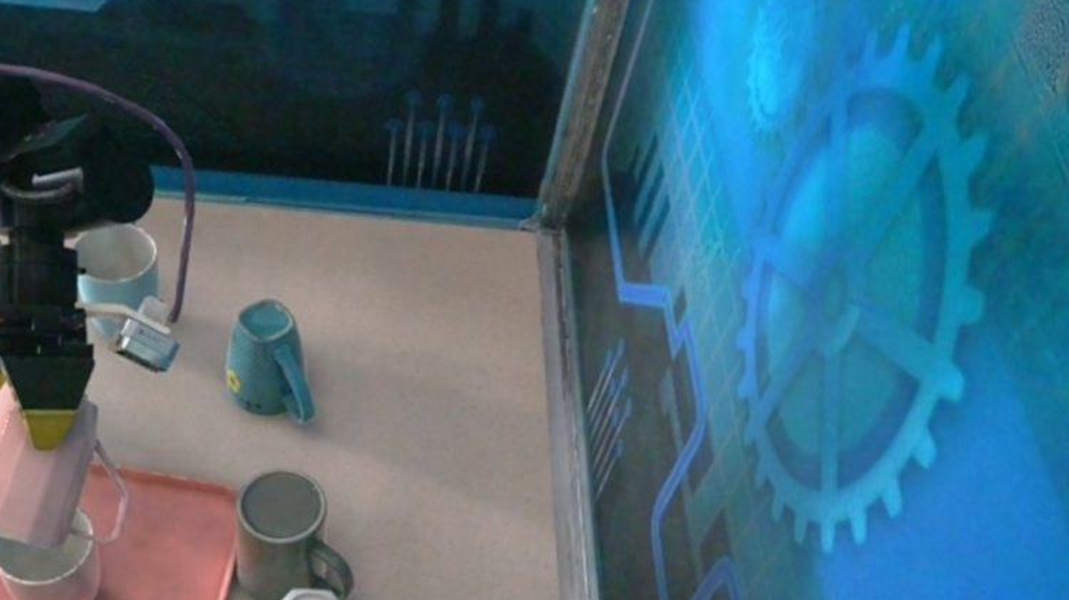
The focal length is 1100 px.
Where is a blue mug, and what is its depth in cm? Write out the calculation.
Pixel: (263, 368)
Opposite edges: (253, 303), (274, 415)
Size in pixels = sqrt((274 - 253)^2 + (415 - 303)^2) = 114 px
True size: about 11.9 cm
Distance = focal length * true size / size in pixels = 1100 * 11.9 / 114 = 114.8 cm
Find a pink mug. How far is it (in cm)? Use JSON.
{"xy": [37, 500], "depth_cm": 75.0}
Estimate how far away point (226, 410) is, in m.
1.12
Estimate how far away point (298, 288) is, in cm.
123.5
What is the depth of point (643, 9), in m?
1.08
